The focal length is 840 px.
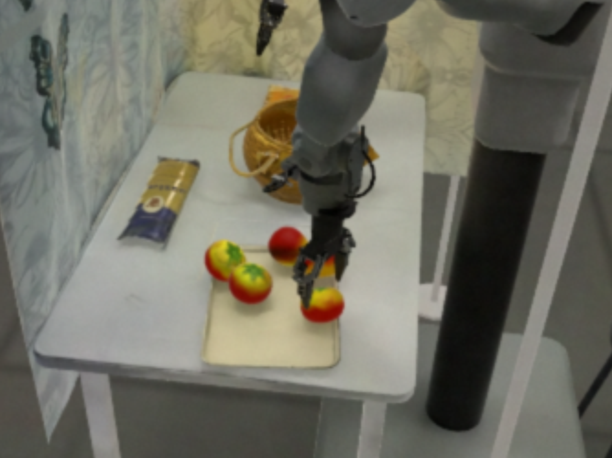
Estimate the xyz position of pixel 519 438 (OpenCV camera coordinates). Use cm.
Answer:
(46.8, 46.1, 182.8)

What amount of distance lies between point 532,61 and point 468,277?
1.652 ft

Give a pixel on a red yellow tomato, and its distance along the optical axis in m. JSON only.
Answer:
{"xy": [251, 286], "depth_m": 1.390}

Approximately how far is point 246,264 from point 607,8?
686 millimetres

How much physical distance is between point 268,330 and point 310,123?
0.425 metres

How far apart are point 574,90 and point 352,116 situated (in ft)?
1.418

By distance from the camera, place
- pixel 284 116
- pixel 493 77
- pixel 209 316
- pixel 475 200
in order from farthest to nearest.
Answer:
pixel 284 116 → pixel 475 200 → pixel 209 316 → pixel 493 77

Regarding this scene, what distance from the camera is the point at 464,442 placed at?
5.956ft

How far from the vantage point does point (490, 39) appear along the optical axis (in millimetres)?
1219

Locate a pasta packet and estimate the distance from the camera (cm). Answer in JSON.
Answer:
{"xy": [145, 215], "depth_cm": 158.8}

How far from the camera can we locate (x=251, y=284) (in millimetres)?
1390

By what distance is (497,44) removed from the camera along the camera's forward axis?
1.214m

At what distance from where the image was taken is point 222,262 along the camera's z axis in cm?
143.2

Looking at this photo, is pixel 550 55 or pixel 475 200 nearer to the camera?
pixel 550 55

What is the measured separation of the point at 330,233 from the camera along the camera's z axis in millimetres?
1270

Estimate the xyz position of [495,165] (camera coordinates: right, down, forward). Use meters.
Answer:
(0.325, -0.109, 1.436)

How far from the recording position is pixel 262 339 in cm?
136.2

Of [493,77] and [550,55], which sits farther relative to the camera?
[493,77]

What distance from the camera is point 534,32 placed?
1.059m
